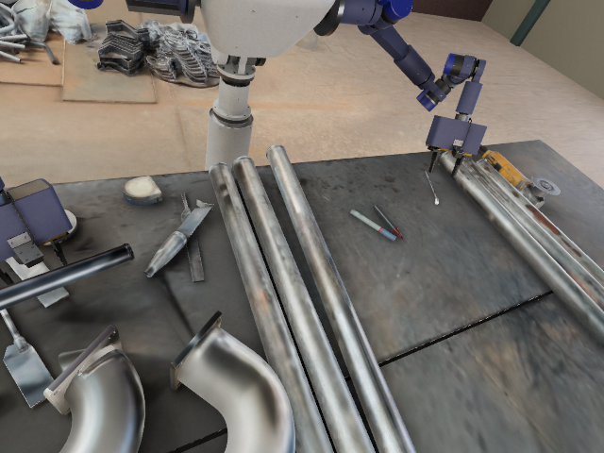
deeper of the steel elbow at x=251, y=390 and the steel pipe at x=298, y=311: the steel pipe
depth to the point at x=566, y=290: 0.871 m
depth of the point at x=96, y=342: 0.474 m
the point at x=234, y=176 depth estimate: 0.915 m
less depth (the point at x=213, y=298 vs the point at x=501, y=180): the point at x=213, y=298
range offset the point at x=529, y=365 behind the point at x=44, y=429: 0.263 m
